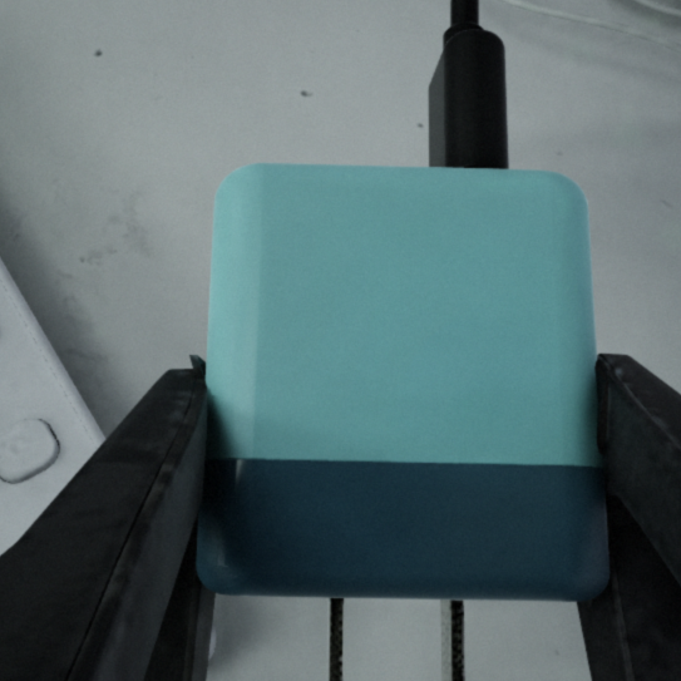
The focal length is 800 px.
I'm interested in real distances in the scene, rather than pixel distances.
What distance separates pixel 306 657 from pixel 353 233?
0.15 metres

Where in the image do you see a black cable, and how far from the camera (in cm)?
(463, 1), 10.2 cm

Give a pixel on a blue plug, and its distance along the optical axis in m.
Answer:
[385,324], 0.080 m

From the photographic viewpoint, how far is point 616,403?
0.254 feet

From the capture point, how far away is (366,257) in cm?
8.2

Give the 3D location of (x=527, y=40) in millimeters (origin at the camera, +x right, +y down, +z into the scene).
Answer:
(78, -125, 340)

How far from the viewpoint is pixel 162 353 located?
0.25m

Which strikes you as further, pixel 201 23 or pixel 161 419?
pixel 201 23

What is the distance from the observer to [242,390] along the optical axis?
0.257 ft

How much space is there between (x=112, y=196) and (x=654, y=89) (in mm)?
215

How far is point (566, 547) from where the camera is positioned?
7.6 cm

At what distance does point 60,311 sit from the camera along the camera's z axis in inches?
10.21

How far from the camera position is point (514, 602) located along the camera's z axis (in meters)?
0.21

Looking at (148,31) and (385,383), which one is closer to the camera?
(385,383)

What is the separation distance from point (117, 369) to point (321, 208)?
0.18m

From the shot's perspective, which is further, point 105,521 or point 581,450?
point 581,450

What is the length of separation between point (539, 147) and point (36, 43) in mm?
212

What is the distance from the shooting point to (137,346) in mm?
252

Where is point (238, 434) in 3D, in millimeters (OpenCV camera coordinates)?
(-10, 9, 77)
